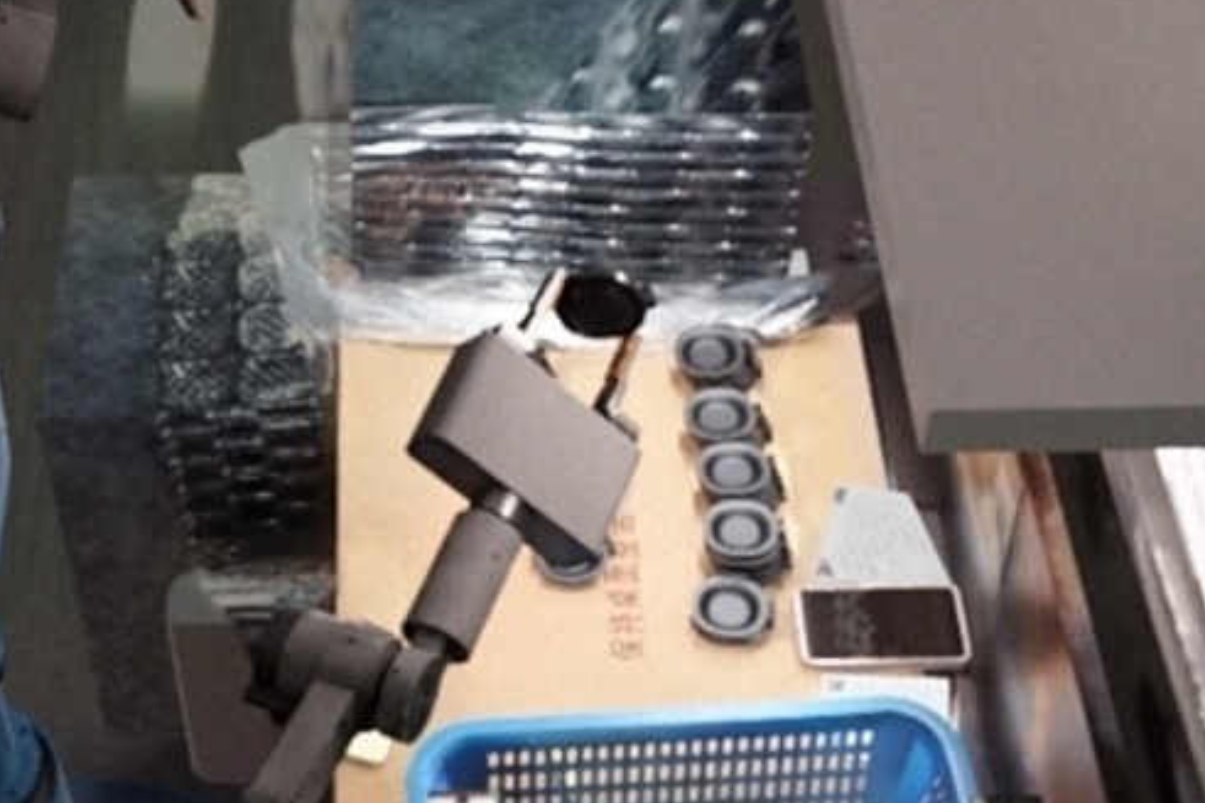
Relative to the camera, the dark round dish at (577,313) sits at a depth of 1.40 meters.
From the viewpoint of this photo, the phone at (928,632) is 1.72 meters away.
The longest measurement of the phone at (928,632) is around 0.13 meters.
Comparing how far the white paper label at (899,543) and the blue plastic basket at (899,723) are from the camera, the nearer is the blue plastic basket.
